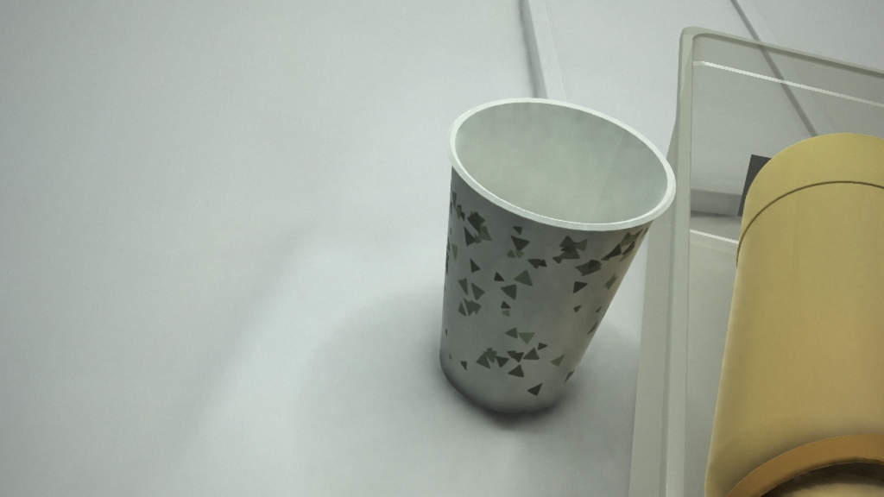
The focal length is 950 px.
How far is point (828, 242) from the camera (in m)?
0.382
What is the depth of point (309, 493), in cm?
35.6
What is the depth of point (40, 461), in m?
0.349
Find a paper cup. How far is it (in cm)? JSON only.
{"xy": [599, 189], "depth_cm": 40.0}
